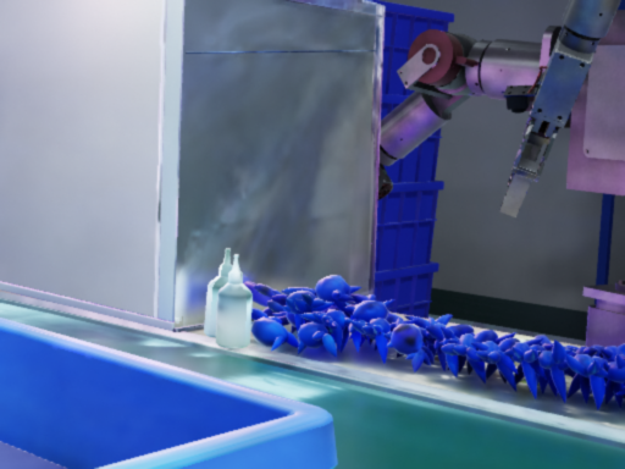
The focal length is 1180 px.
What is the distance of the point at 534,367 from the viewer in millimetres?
1109

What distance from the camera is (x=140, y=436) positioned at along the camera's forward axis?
0.699 meters

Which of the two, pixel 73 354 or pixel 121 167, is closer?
pixel 73 354

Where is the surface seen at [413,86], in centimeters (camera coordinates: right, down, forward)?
(17.5, -25.7, 204.5)

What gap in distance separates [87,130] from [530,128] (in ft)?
1.706

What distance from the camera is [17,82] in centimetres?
149.5

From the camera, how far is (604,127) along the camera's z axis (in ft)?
5.860

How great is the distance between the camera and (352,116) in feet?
5.090

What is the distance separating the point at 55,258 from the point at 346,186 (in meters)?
0.384

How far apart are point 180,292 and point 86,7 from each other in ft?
1.183

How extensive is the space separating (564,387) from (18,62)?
2.651ft

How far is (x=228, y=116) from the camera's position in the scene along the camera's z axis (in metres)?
1.366

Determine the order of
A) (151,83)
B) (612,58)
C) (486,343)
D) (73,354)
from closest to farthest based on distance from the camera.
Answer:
1. (73,354)
2. (486,343)
3. (151,83)
4. (612,58)

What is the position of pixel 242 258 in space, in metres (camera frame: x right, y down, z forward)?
(-0.083, 0.028, 1.402)

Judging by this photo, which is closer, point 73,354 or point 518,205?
point 73,354

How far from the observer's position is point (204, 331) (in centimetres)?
131.3

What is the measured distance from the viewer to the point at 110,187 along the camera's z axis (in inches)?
54.55
